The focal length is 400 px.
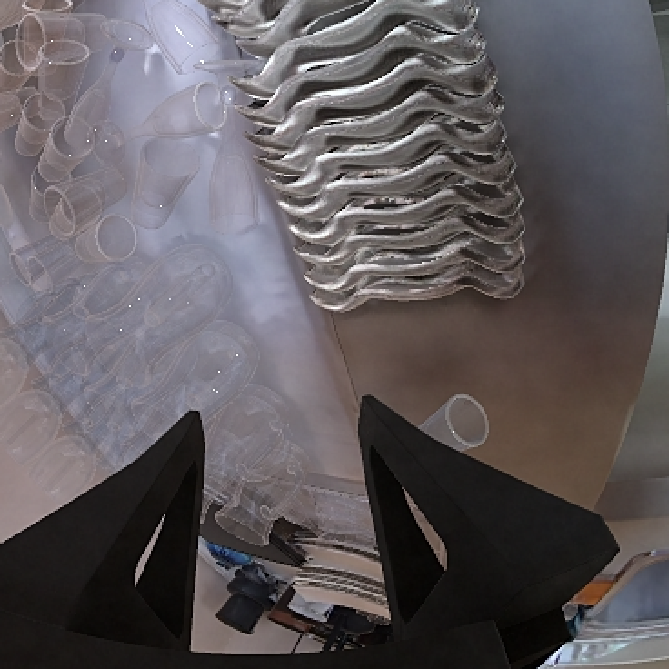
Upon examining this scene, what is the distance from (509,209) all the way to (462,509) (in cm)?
12.2

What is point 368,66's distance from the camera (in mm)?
122

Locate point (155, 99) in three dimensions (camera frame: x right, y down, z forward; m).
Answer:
(-0.098, -0.131, 0.178)

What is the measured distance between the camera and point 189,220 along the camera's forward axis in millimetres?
224

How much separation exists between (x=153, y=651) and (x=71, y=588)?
1.4 centimetres

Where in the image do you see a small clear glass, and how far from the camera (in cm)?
(75,29), 13.0 cm

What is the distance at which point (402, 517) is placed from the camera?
0.309 feet

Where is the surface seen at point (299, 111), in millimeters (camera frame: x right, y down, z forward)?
(-12, -88, 140)

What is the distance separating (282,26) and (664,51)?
709 mm

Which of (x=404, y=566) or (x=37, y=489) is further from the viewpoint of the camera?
(x=37, y=489)

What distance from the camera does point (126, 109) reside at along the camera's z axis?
187 mm

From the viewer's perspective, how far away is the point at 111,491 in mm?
60

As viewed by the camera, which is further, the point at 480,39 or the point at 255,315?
the point at 255,315

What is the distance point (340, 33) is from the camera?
0.378 feet

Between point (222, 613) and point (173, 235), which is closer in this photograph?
point (173, 235)

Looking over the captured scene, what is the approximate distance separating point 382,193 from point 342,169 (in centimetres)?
2.0

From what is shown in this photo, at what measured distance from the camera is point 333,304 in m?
0.197

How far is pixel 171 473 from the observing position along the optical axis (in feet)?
0.250
